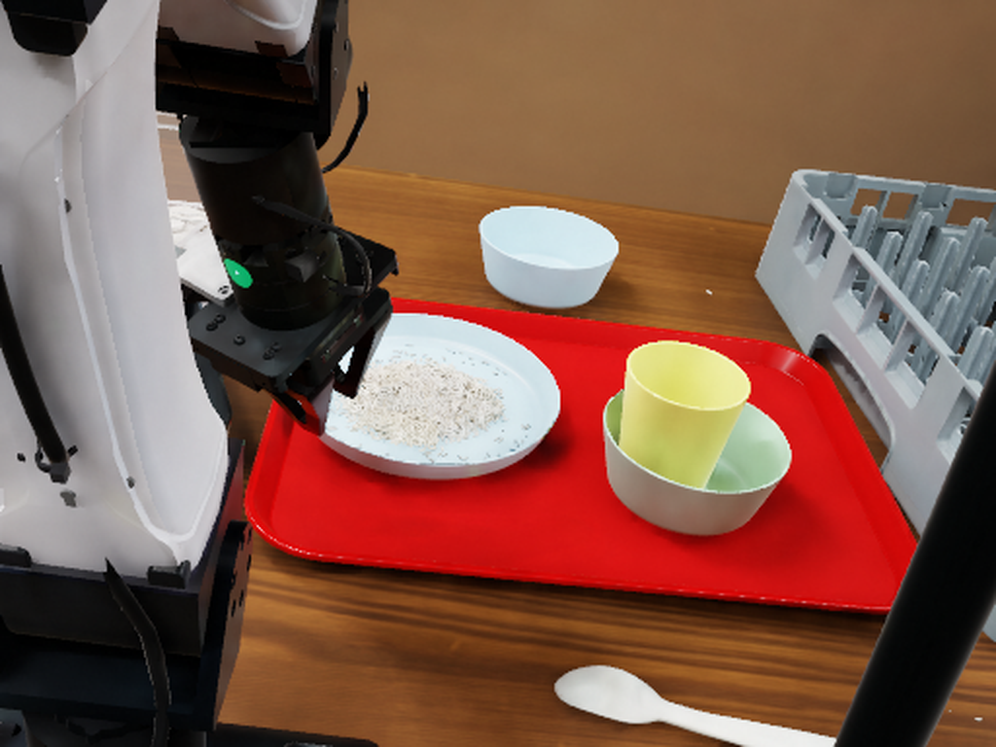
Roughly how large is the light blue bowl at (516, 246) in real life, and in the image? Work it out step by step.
Physical size ≈ 11.5 cm
Edge pixels: (484, 257), (614, 257)
Size in the image = 614 − 484 = 130 px
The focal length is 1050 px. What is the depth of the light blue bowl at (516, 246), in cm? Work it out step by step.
Distance from the camera = focal length × physical size ÷ size in the image = 1050 × 11.5 ÷ 130 = 92.9 cm
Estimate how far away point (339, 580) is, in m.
0.585
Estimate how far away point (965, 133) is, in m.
1.065
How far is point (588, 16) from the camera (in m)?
1.012
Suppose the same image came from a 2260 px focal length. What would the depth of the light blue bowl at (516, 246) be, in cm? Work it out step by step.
Distance from the camera = focal length × physical size ÷ size in the image = 2260 × 11.5 ÷ 130 = 199.9 cm
